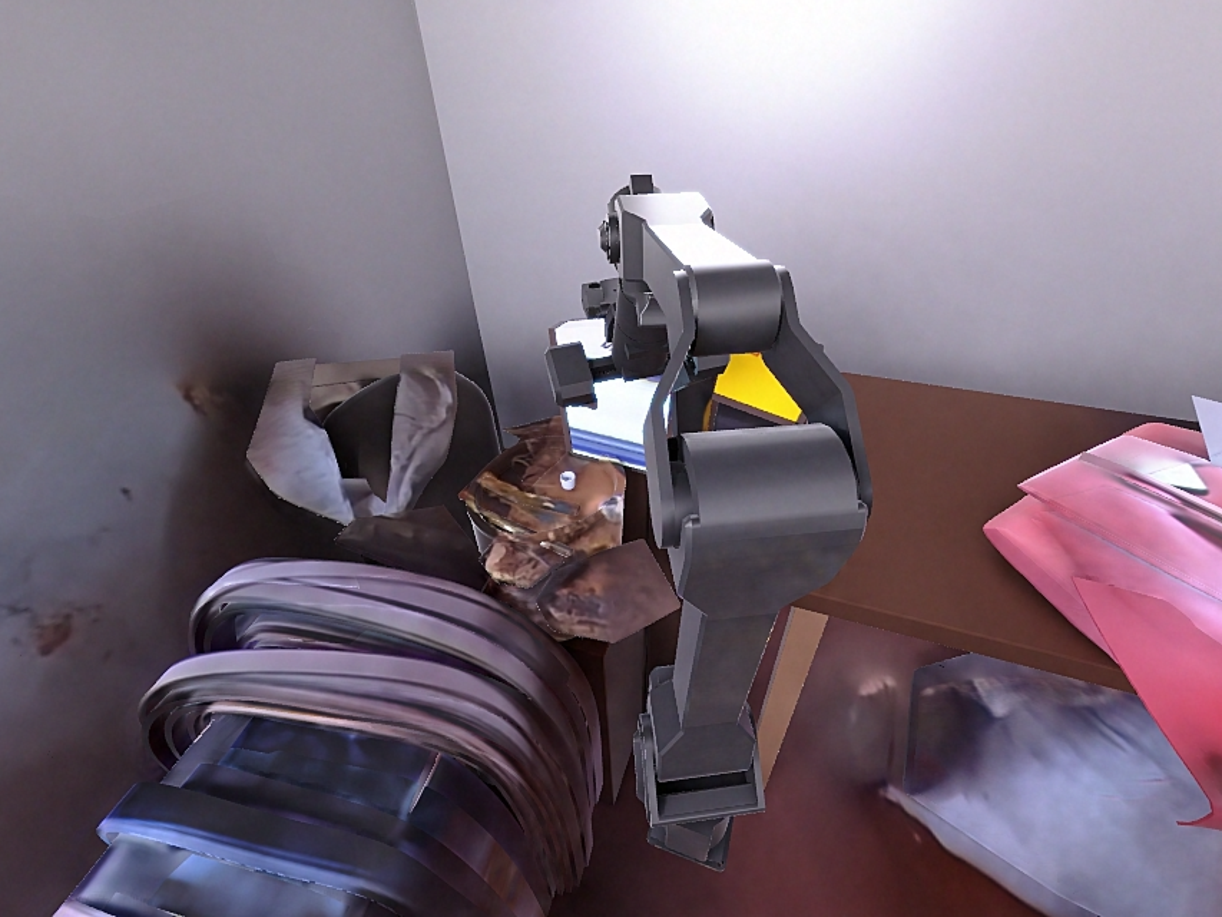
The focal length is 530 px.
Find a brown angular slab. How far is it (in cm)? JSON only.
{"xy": [599, 592], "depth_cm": 65.9}
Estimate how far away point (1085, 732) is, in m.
1.082
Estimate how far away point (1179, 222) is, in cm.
139.6
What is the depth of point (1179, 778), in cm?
99.9
